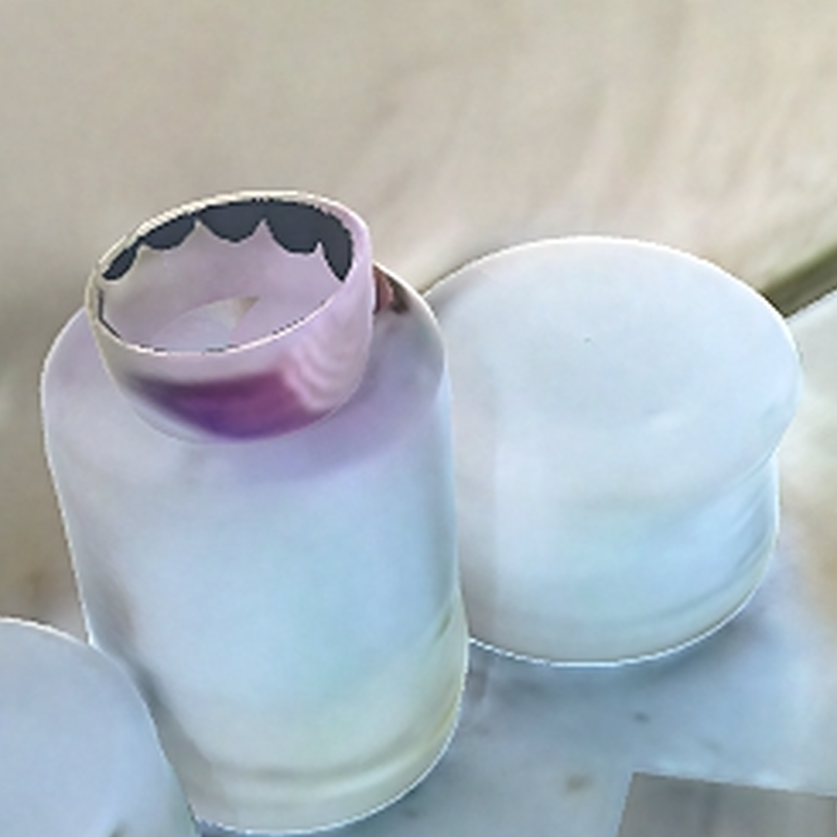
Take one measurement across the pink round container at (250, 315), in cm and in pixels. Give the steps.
Actual size: about 9.5 cm
Edge pixels: (106, 368), (378, 269)
Size in pixels = sqrt((378 - 106)^2 + (368 - 269)^2) = 289 px
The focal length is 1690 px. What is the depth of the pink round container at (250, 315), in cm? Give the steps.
Distance = focal length * actual size / size in pixels = 1690 * 9.5 / 289 = 55.6 cm
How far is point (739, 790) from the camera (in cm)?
67.8
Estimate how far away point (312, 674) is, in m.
0.620
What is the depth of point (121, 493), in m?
0.571
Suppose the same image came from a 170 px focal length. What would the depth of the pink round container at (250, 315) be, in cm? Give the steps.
Distance = focal length * actual size / size in pixels = 170 * 9.5 / 289 = 5.6 cm
